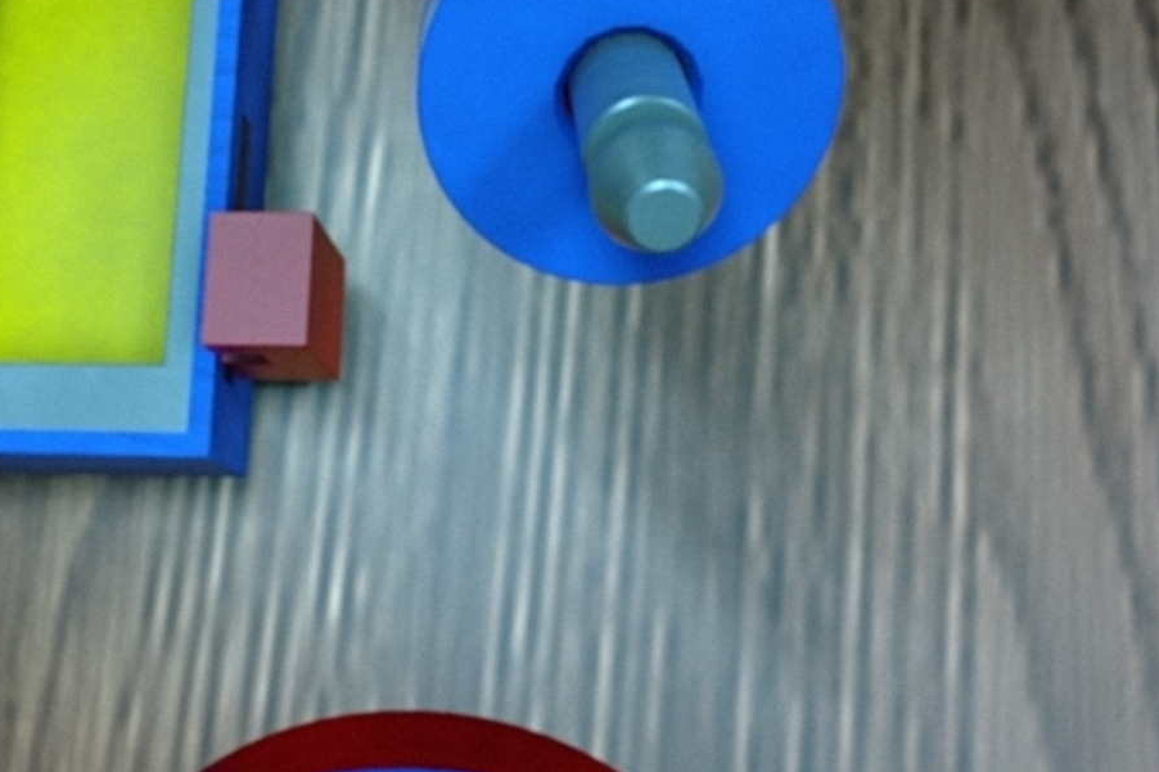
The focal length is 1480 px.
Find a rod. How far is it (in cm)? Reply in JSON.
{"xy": [653, 180], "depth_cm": 10.7}
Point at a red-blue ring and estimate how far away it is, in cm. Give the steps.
Position in the image: (751, 57)
Opposite edges: (417, 70), (844, 70)
Size in pixels = 844 − 417 = 427 px
Real size ≈ 3.8 cm
Distance from the camera = focal length × real size / size in pixels = 1480 × 3.8 / 427 = 13.2 cm
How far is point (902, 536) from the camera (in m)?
0.25
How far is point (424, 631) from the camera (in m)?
0.26
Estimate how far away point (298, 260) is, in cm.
23.3
